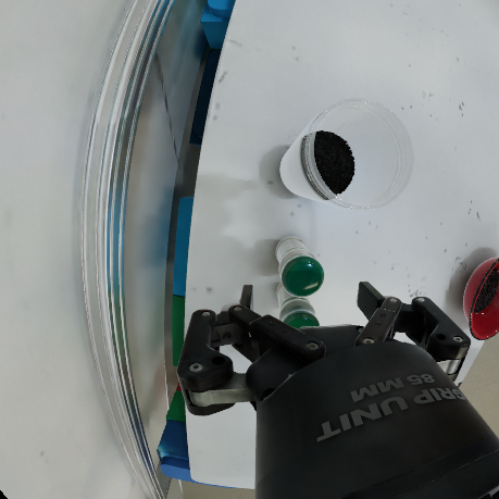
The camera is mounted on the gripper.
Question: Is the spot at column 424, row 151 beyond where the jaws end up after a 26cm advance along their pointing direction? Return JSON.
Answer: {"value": false}

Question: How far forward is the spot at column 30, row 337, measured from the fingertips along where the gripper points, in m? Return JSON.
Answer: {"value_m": 0.011}

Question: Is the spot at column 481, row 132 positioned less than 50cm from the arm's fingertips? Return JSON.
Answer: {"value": true}

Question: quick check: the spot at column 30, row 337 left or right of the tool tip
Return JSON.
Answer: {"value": "left"}

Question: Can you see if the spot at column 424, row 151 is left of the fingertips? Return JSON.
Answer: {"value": false}

